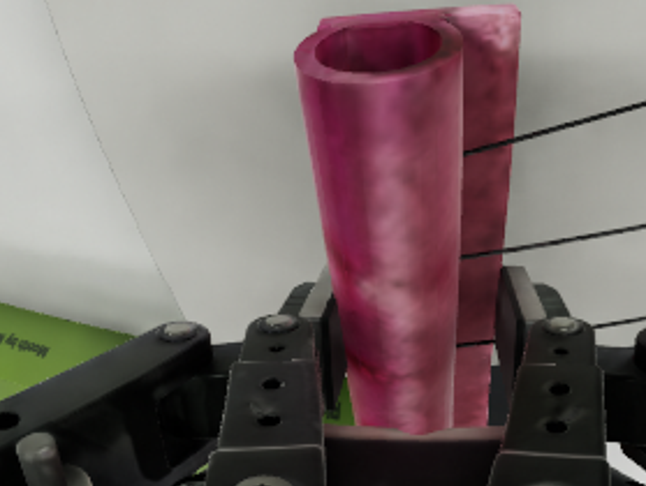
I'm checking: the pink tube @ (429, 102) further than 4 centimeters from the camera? yes
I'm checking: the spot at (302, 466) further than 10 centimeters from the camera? no
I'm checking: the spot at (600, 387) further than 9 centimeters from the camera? no
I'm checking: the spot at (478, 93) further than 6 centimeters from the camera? yes
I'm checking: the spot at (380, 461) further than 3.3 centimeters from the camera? yes
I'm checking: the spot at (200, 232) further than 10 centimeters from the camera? yes
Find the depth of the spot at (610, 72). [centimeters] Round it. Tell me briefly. Roughly 13 centimeters.
